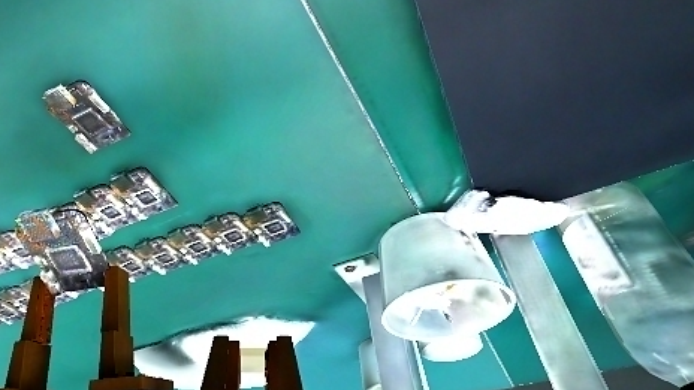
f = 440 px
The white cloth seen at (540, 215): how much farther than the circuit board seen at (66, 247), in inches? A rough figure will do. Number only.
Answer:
7
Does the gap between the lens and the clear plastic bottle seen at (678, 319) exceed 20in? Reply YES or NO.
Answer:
NO
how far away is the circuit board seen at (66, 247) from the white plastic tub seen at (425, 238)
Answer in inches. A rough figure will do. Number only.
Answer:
11
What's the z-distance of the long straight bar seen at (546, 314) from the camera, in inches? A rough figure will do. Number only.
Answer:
15
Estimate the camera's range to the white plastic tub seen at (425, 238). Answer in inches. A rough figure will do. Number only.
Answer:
15
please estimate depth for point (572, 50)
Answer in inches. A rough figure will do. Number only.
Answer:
12
